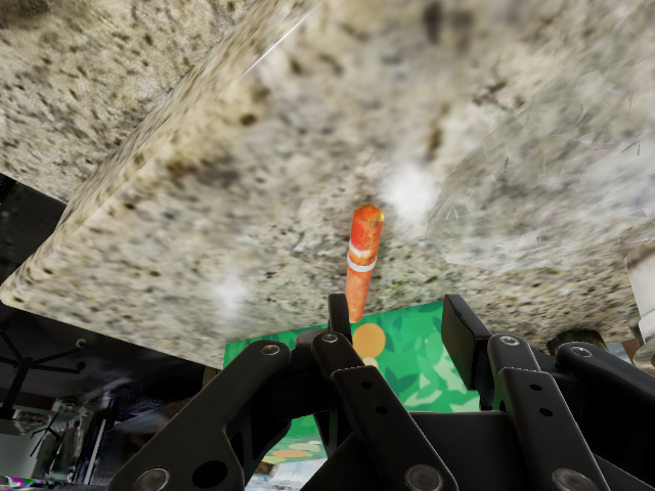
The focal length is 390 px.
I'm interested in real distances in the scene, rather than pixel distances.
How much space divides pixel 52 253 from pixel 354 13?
9.59 inches

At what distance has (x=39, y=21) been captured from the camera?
25.0 cm

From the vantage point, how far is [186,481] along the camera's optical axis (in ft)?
0.229

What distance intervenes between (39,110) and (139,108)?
0.252ft

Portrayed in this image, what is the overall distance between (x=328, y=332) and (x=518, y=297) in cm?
27.0

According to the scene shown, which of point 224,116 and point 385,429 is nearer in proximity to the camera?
point 385,429

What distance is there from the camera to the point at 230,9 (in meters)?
0.249

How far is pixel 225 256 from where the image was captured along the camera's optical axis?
0.882 ft

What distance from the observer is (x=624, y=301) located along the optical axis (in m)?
0.350

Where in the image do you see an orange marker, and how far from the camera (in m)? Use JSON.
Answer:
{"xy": [355, 293], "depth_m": 0.280}

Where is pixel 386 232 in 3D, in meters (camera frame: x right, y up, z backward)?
(0.039, 0.008, -0.256)

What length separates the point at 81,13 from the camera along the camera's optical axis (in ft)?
0.812

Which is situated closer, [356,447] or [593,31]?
[356,447]

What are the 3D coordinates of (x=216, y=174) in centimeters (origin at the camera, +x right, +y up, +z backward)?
(-6.0, 3.8, -20.9)

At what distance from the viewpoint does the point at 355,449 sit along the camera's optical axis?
0.081m

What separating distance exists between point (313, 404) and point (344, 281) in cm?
18.8

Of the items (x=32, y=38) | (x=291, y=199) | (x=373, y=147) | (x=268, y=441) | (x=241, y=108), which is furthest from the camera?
(x=32, y=38)

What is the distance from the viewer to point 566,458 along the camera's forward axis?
0.071 meters
